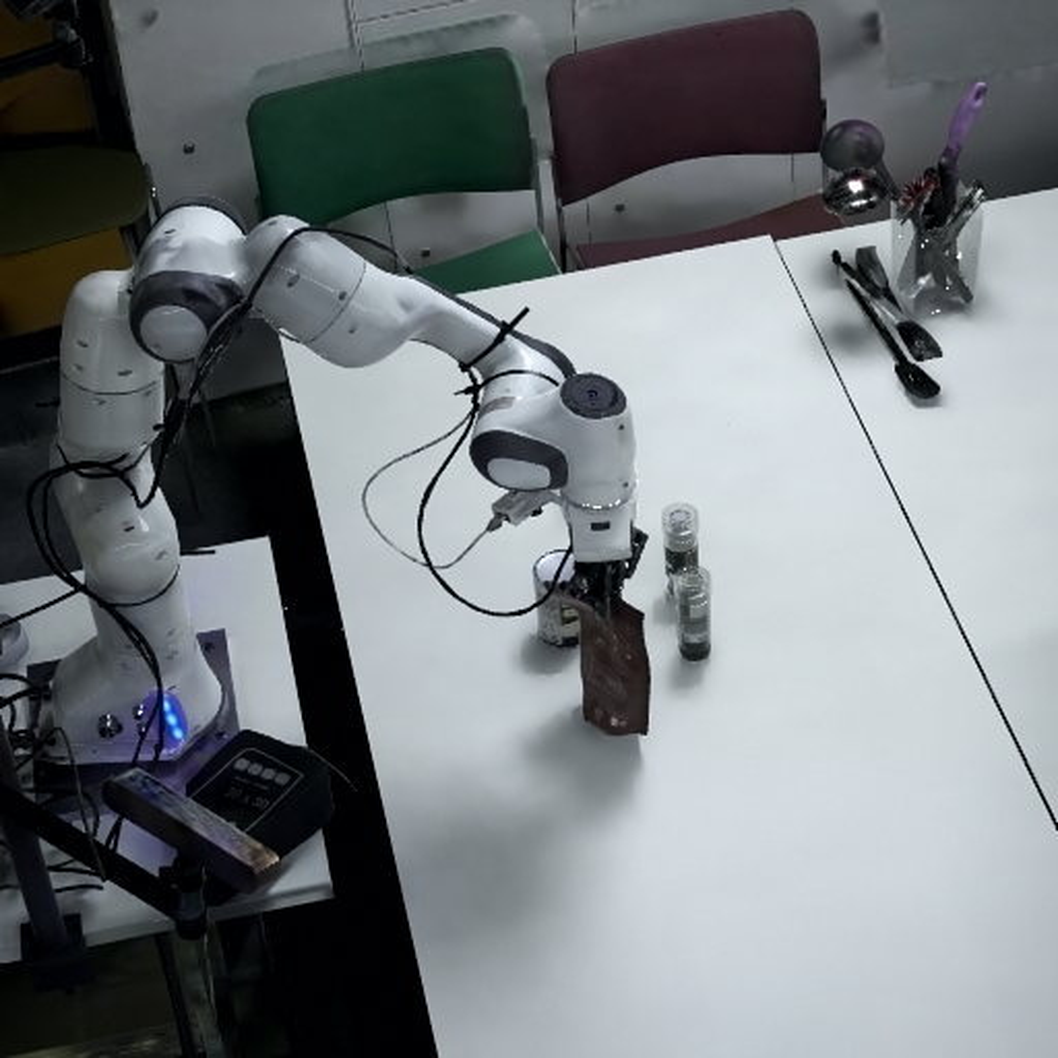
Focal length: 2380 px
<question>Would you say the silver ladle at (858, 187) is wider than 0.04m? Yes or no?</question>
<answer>Yes</answer>
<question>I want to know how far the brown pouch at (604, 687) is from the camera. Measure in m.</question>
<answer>2.85m</answer>
